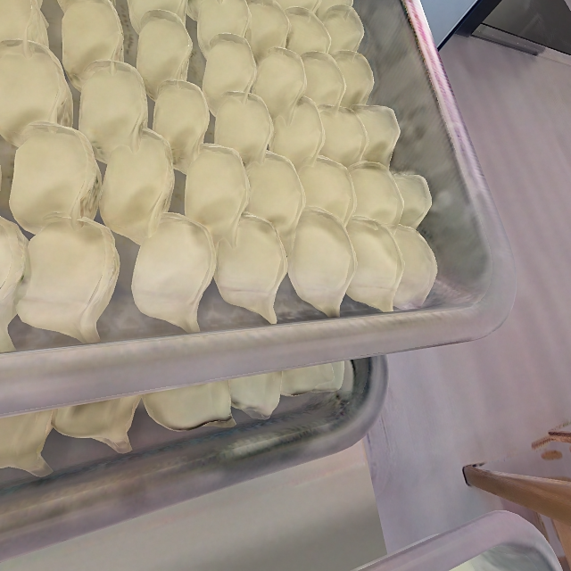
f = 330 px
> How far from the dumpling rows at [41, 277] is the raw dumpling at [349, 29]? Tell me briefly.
roughly 21.8 centimeters
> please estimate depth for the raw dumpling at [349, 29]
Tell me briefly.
It's about 20.4 centimeters away.
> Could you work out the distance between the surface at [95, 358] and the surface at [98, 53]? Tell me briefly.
It's about 13.0 centimeters.
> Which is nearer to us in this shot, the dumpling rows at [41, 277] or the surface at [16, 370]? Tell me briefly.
Should be the surface at [16, 370].
